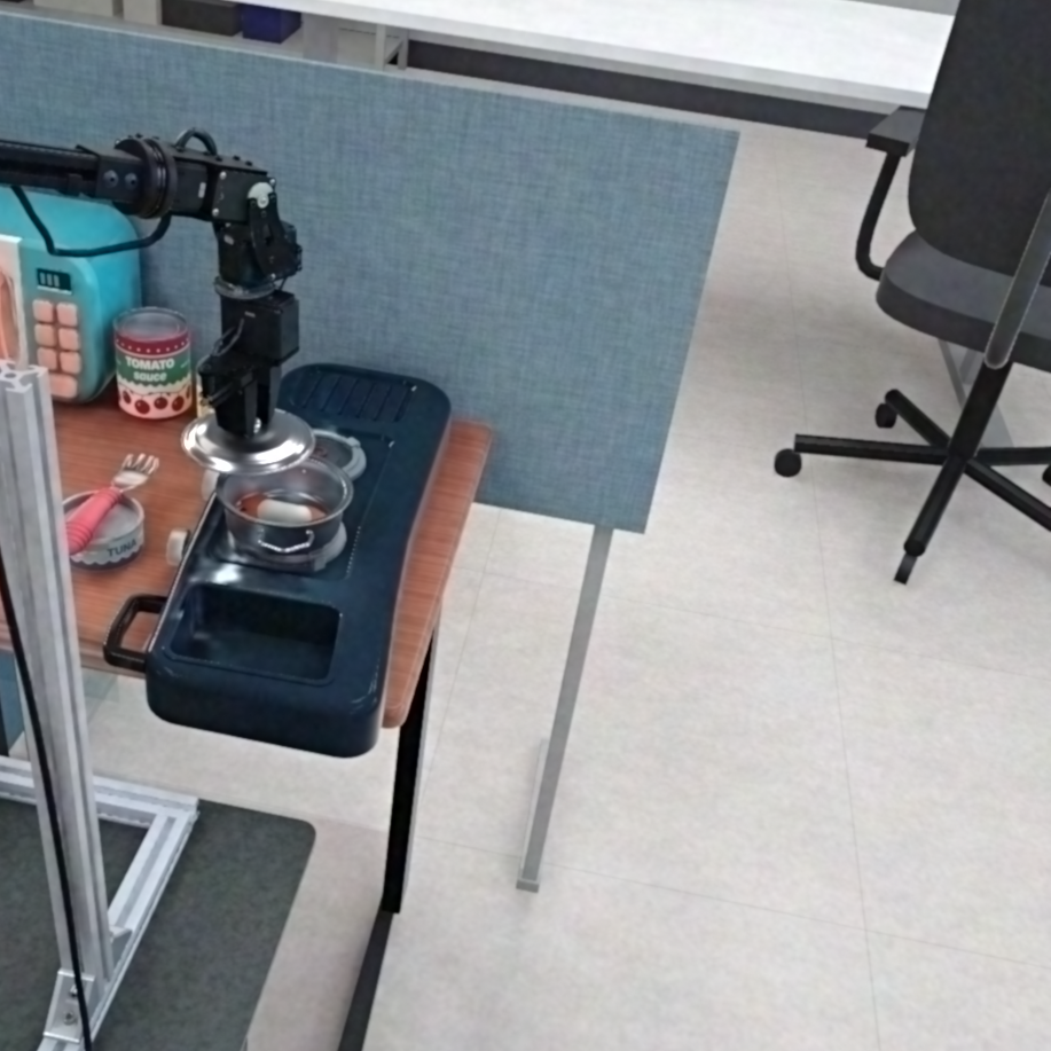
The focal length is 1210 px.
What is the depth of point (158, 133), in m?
1.050
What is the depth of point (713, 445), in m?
2.525
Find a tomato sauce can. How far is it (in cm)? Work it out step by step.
Pixel: (141, 369)
Opposite edges: (150, 307), (155, 421)
Apparent span = √((155 - 150)² + (421 - 307)²) = 114 px
Physical span ≈ 10.4 cm
Depth = focal length × physical span / apparent span = 1210 × 10.4 / 114 = 110.4 cm
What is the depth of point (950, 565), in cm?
225.7
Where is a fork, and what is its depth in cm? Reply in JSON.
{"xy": [86, 517], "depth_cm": 88.4}
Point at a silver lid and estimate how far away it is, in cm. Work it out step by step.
Pixel: (282, 440)
Opposite edges: (181, 444), (315, 442)
Apparent span = √((315 - 181)² + (444 - 442)²) = 134 px
Physical span ≈ 9.4 cm
Depth = focal length × physical span / apparent span = 1210 × 9.4 / 134 = 84.9 cm
